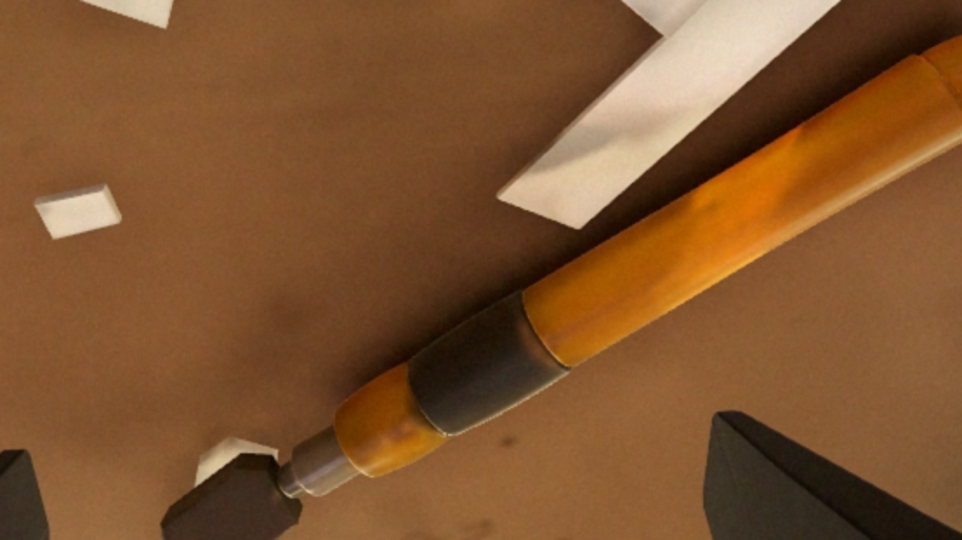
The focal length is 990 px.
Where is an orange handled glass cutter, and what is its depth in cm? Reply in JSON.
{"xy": [207, 526], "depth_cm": 18.2}
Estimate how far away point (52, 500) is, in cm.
19.9
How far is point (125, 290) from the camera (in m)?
0.17
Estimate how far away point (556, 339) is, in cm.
15.4
